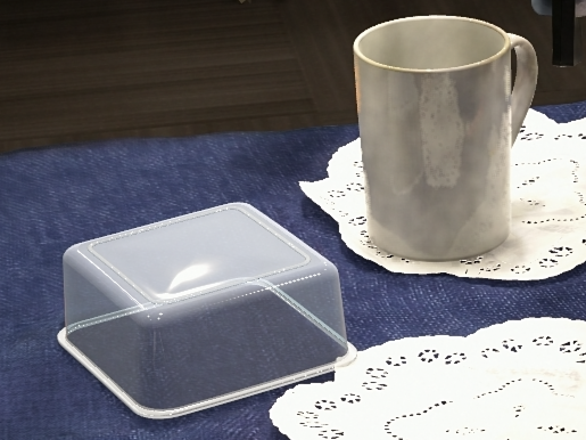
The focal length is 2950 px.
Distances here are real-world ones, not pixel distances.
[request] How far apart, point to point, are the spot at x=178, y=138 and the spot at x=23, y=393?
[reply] 0.4 metres
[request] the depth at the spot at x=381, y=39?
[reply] 1.7 metres
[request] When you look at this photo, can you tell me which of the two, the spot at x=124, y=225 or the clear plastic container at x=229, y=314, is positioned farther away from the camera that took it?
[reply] the spot at x=124, y=225
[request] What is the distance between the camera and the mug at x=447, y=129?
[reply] 1.7 metres
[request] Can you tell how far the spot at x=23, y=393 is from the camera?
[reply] 1.6 metres
